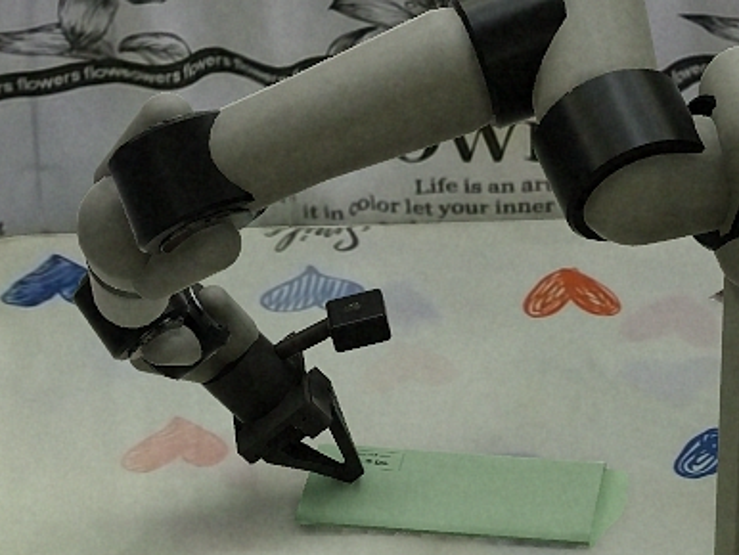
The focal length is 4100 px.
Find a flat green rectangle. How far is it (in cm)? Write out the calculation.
Location: (537, 508)
Edges: (306, 481), (623, 506)
Apparent span = sqrt((623 - 306)**2 + (506 - 481)**2) = 318 px
Actual span ~ 23.3 cm
Depth = focal length * actual span / apparent span = 4100 * 23.3 / 318 = 300.4 cm
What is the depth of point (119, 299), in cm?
270.1
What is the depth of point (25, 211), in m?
3.34
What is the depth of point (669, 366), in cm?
315.4
